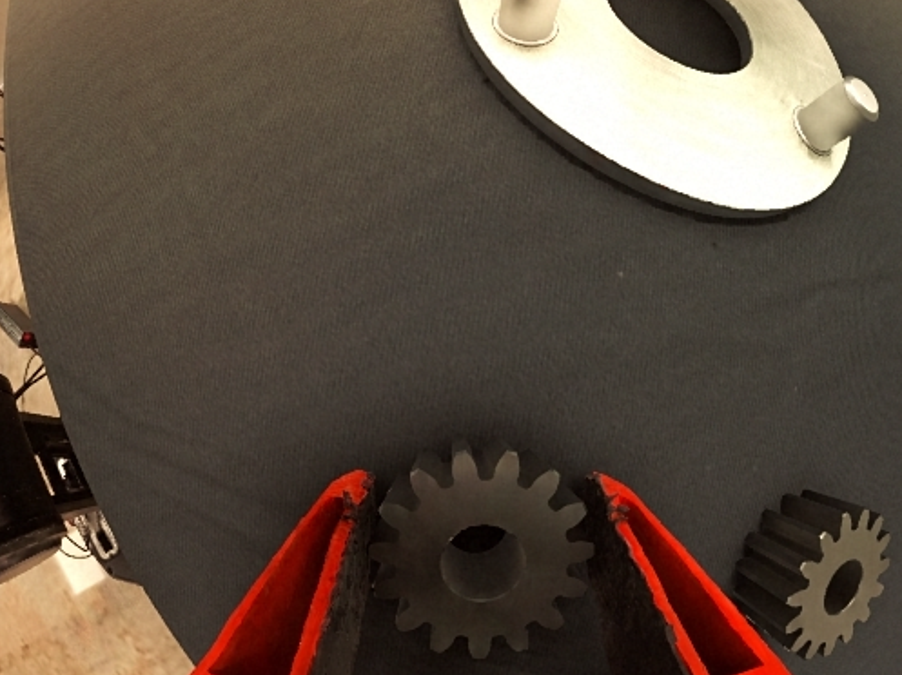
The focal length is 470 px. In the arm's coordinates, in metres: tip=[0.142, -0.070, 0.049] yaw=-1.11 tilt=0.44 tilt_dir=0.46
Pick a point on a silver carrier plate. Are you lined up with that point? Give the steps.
Silver carrier plate: at (775, 153)
Where the gripper would land: (475, 502)
Error right in the image ≈ 0.083 m
Error up in the image ≈ 0.094 m
Image right, in the arm's axes = (cos(yaw), sin(yaw)) = (cos(-1.11), sin(-1.11)) = (0.445, -0.896)
Image up, in the arm's axes = (-sin(yaw), cos(yaw)) = (0.896, 0.445)
Move = error right × image right + error up × image up = 0.083 × (0.445, -0.896) + 0.094 × (0.896, 0.445) = (0.121, -0.033) m
New position = tip + move = (0.142, -0.070) + (0.121, -0.033) = (0.263, -0.103) m
Distance to move = √(0.121² + (-0.033)²) = 0.125 m
Lined up (within 0.02 m)? 0.125 ≥ 0.02, so no
